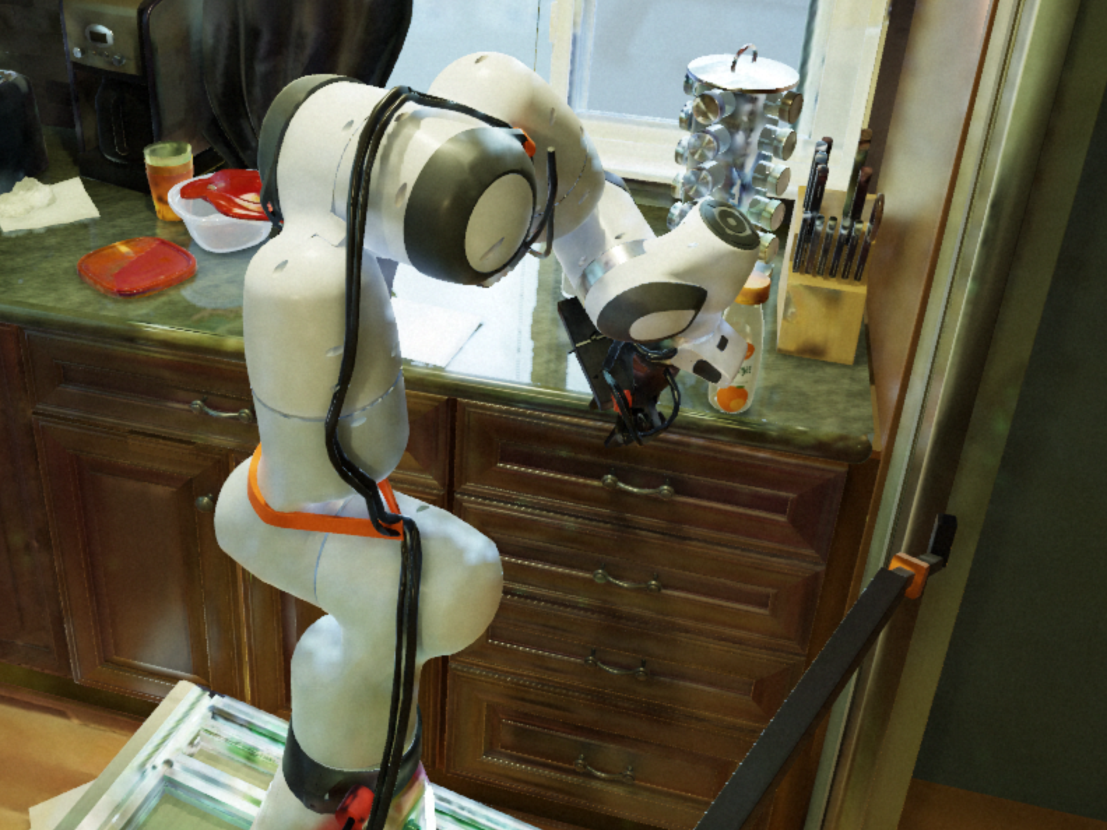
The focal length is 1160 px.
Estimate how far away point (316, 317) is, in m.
0.750
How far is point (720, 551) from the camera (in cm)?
158.0
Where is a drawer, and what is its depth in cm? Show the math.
Position in the image: (573, 450)
Endpoints: (455, 449), (838, 513)
Apparent size = √((838 - 455)² + (513 - 449)²) = 388 px
True size ≈ 51.6 cm
Distance = focal length · true size / apparent size = 1160 · 51.6 / 388 = 154.3 cm
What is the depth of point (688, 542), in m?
1.589
